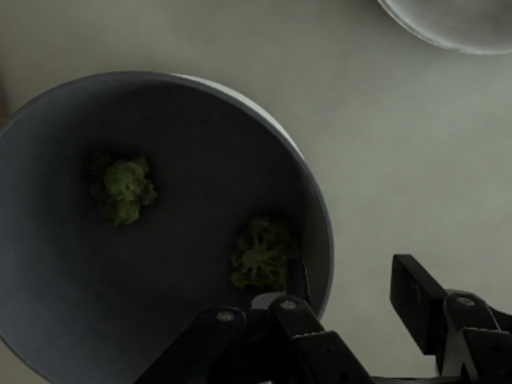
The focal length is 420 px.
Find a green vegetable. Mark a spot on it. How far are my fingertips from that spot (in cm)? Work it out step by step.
Where the fingertips would meet: pixel (345, 276), depth ≈ 17.1 cm
Green vegetable: pixel (117, 197), depth ≈ 29.2 cm
Ahead = object depth - fingertip depth = 29.2 - 17.1 = 12.1 cm
Right of the fingertips ≈ -13.5 cm
Down from the fingertips ≈ -3.8 cm
Distance = √(ahead² + right² + down²) = √(12.1² + (-13.5)² + (-3.8)²) = 18.5 cm
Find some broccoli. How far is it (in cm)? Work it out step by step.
Location: (248, 242)
Opposite edges: (257, 286), (273, 217)
Size in pixels = √((273 - 257)² + (286 - 217)²) = 71 px
Real size ≈ 5.6 cm
Distance from the camera = focal length × real size / size in pixels = 420 × 5.6 / 71 = 33.1 cm
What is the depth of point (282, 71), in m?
0.309
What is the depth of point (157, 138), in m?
0.308
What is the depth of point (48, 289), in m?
0.288
